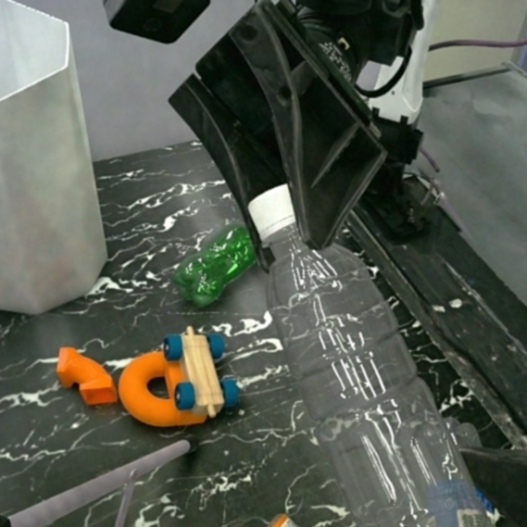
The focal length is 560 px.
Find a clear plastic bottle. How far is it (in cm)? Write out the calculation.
Pixel: (320, 329)
Endpoints: (315, 432), (424, 381)
Size in the image = √((424 - 315)² + (432 - 381)²) = 120 px
Physical size ≈ 6.0 cm
Distance = focal length × physical size / size in the image = 560 × 6.0 / 120 = 28.0 cm
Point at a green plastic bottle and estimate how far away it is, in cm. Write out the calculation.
Pixel: (215, 265)
Endpoints: (202, 246), (231, 281)
Size in the image = √((231 - 202)² + (281 - 246)²) = 45 px
Physical size ≈ 5.6 cm
Distance = focal length × physical size / size in the image = 560 × 5.6 / 45 = 69.7 cm
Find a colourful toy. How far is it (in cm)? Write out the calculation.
Pixel: (205, 394)
Endpoints: (120, 397), (214, 368)
Size in the image = √((214 - 120)² + (397 - 368)²) = 98 px
Physical size ≈ 10.0 cm
Distance = focal length × physical size / size in the image = 560 × 10.0 / 98 = 57.1 cm
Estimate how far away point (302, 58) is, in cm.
28.4
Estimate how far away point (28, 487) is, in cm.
55.1
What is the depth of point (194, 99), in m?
0.307
